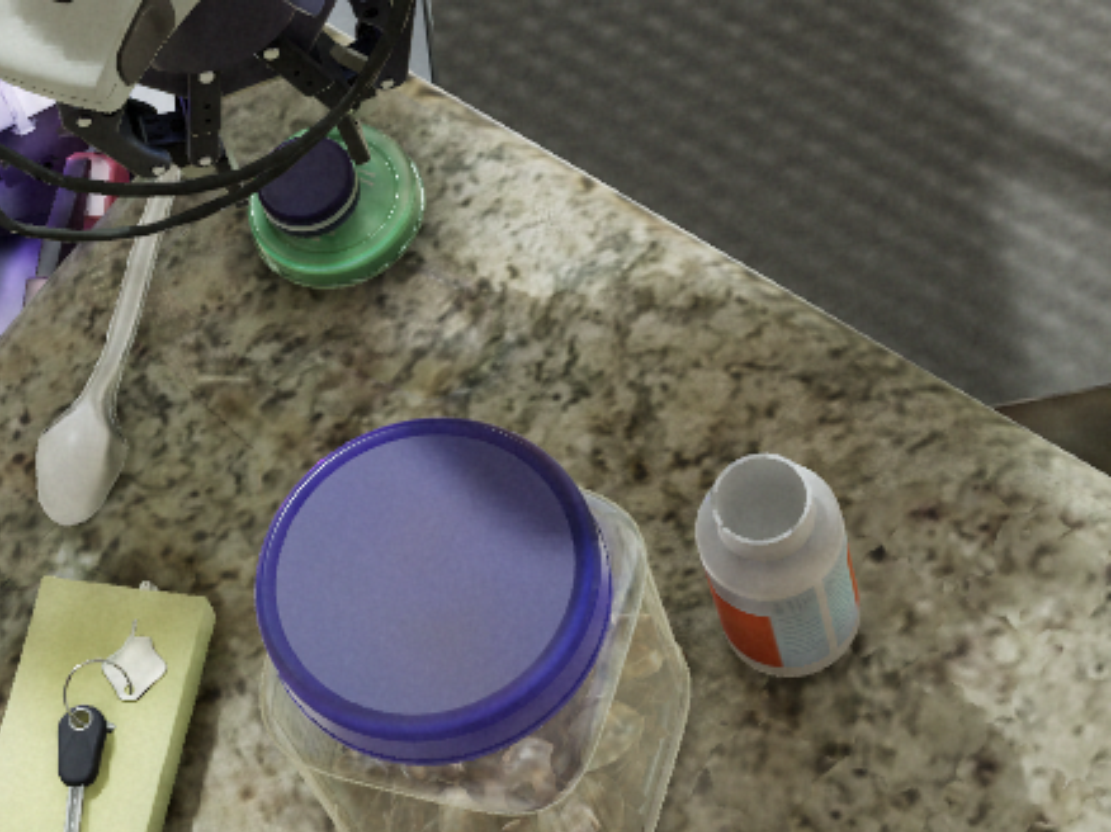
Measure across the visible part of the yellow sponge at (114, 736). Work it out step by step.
Physical size: about 6.9 cm
Edges: (7, 710), (180, 753)
Apparent size = sqrt((180 - 7)^2 + (753 - 710)^2) = 178 px
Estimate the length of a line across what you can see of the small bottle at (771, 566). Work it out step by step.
Physical size: about 5.0 cm
Edges: (710, 586), (847, 543)
Apparent size = sqrt((847 - 710)^2 + (586 - 543)^2) = 144 px
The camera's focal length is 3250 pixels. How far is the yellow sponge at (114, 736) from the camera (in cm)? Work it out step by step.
Distance = focal length * physical size / apparent size = 3250 * 6.9 / 178 = 126.0 cm
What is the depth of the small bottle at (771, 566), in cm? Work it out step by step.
Distance = focal length * physical size / apparent size = 3250 * 5.0 / 144 = 112.8 cm
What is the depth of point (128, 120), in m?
1.213
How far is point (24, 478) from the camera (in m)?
1.295
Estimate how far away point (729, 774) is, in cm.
117.3
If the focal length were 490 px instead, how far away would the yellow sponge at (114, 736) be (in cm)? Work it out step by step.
Distance = focal length * physical size / apparent size = 490 * 6.9 / 178 = 19.0 cm
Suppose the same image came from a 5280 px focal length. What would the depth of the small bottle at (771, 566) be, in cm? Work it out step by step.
Distance = focal length * physical size / apparent size = 5280 * 5.0 / 144 = 183.3 cm
